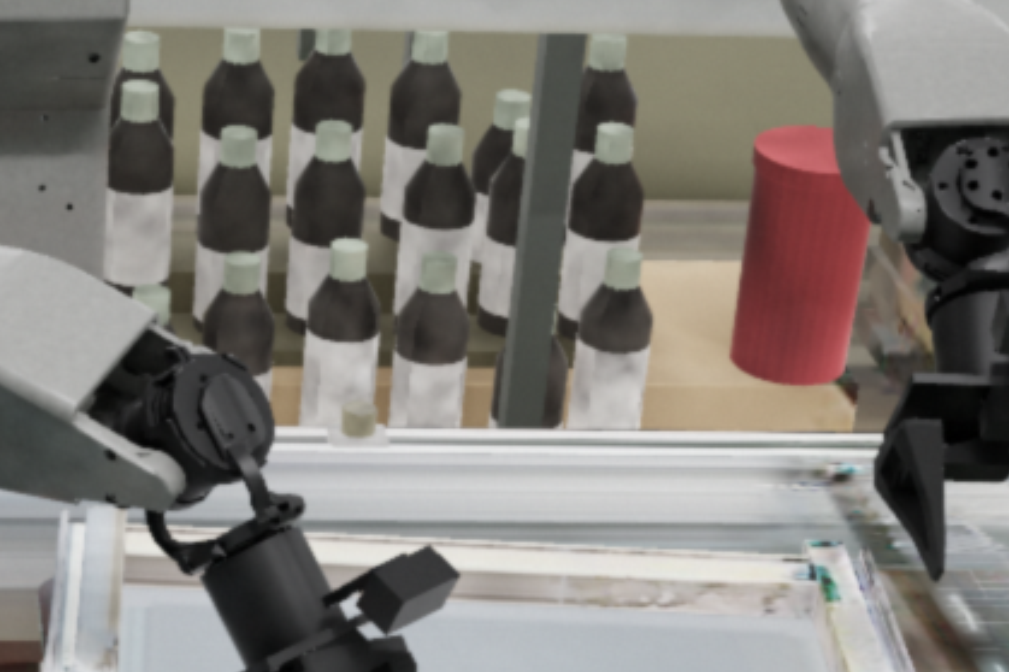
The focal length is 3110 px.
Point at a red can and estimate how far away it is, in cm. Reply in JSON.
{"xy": [788, 196], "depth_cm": 338.2}
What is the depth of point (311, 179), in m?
3.408
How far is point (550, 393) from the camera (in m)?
3.373
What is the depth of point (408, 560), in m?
1.495
